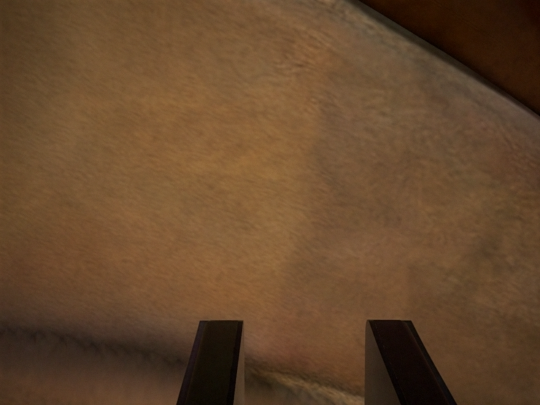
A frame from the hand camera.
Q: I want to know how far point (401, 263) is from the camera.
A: Approximately 21.8 cm
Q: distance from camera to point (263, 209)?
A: Approximately 21.8 cm
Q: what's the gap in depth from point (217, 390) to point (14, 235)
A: Approximately 15.4 cm
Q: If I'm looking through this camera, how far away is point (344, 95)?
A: Approximately 19.7 cm
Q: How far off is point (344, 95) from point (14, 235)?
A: Approximately 13.6 cm
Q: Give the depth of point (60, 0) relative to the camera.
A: Approximately 19.8 cm
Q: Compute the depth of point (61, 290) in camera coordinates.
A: Approximately 24.2 cm
